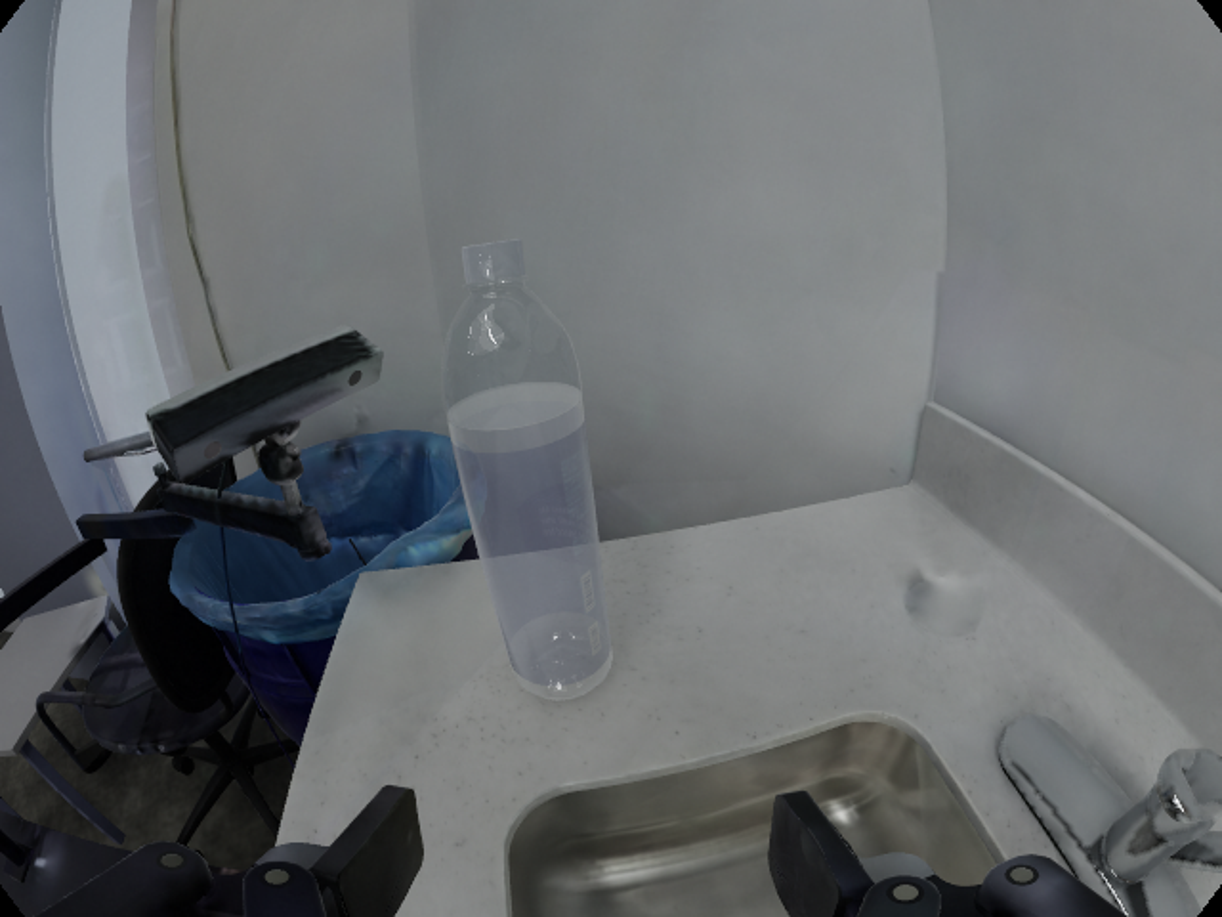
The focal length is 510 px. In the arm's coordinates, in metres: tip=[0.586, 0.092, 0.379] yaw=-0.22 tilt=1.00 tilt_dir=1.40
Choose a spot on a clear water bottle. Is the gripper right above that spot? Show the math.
Clear water bottle: pixel (522, 356)
Spot straight below the gripper: below the image
Error right in the image ≈ -0.030 m
Error up in the image ≈ 0.169 m
Image right, in the arm's axes = (cos(yaw), sin(yaw)) = (cos(-0.22), sin(-0.22)) = (0.976, -0.218)
Image up, in the arm's axes = (-sin(yaw), cos(yaw)) = (0.218, 0.976)
Move = error right × image right + error up × image up = -0.030 × (0.976, -0.218) + 0.169 × (0.218, 0.976) = (0.008, 0.171) m
New position = tip + move = (0.586, 0.092) + (0.008, 0.171) = (0.594, 0.263) m
Distance to move = √(0.008² + 0.171²) = 0.171 m
Lined up (within 0.02 m)? 0.171 ≥ 0.02, so no
